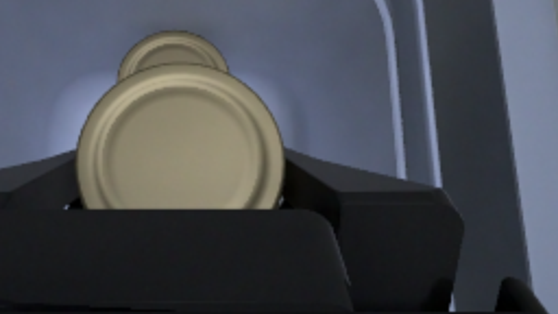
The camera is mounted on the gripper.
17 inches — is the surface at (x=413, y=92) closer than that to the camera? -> Yes
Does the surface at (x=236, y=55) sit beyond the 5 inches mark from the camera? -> Yes
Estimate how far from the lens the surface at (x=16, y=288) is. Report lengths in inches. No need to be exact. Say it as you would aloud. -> Four inches
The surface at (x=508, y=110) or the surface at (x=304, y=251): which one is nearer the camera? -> The surface at (x=304, y=251)
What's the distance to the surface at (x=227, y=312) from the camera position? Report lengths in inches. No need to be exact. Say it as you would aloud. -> Three inches
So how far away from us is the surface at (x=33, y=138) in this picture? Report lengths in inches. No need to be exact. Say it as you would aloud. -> Eleven inches
